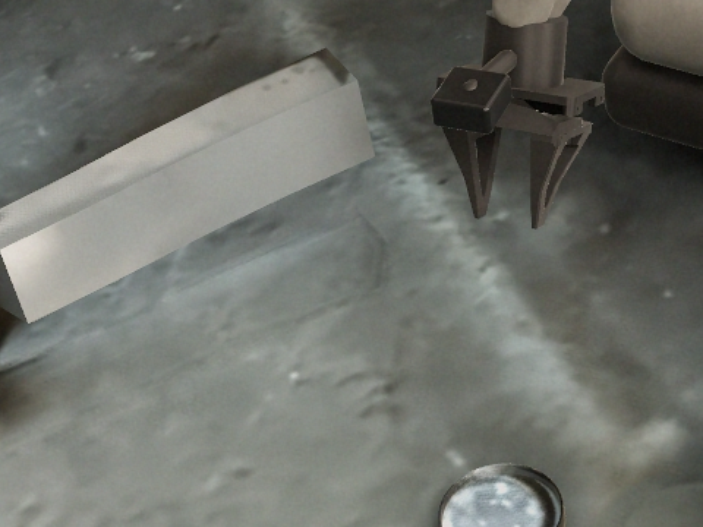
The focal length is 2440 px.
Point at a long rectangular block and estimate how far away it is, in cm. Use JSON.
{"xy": [199, 158], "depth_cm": 196.5}
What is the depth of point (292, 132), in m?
1.99
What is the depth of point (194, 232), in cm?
200.9
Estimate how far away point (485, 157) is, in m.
1.72
